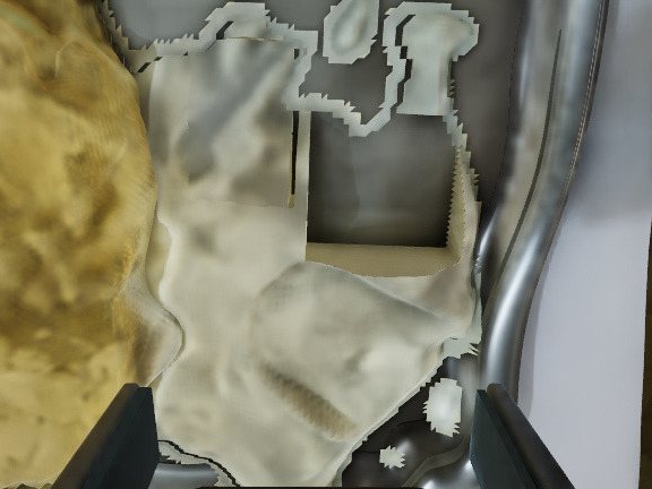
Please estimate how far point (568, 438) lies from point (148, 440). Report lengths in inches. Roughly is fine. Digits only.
9
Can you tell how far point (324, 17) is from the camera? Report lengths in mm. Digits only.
217
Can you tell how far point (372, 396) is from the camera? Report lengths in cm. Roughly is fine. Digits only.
24
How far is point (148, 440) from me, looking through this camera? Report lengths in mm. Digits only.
121
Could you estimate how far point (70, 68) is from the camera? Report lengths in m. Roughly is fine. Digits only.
0.19
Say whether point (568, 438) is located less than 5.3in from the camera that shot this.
nope
